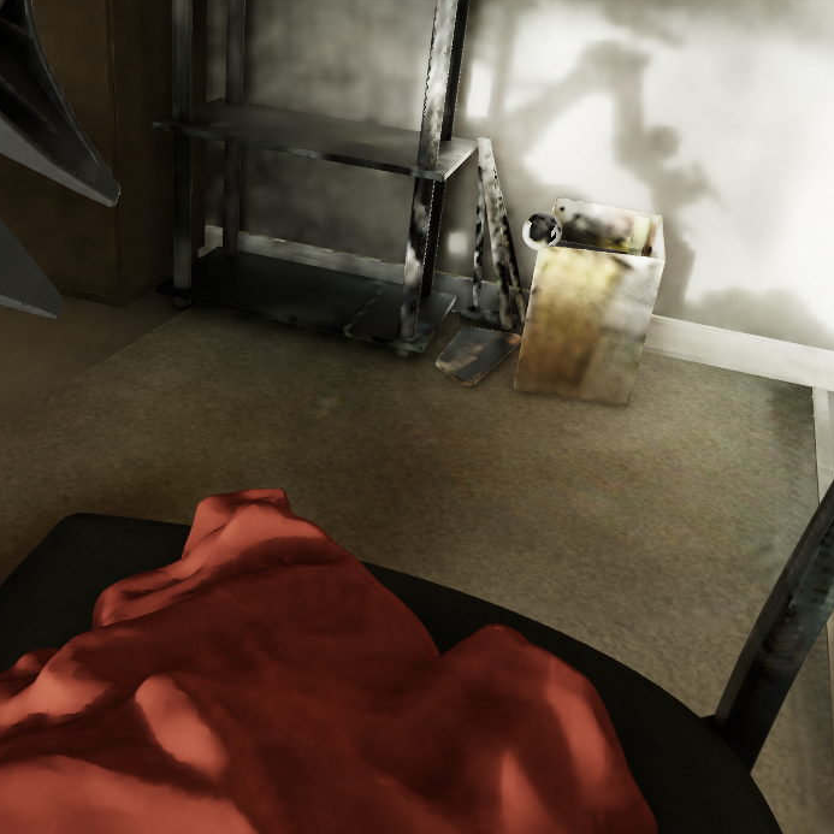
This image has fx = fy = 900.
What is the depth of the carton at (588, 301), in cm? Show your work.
Real span ≈ 22.9 cm
Endpoints: (530, 292), (652, 311)
Apparent span = √((652 − 530)² + (311 − 292)²) = 123 px
Distance = focal length × real span ÷ apparent span = 900 × 22.9 ÷ 123 = 167.6 cm
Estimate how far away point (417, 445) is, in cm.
159.1
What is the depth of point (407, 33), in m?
1.91
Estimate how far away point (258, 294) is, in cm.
200.2
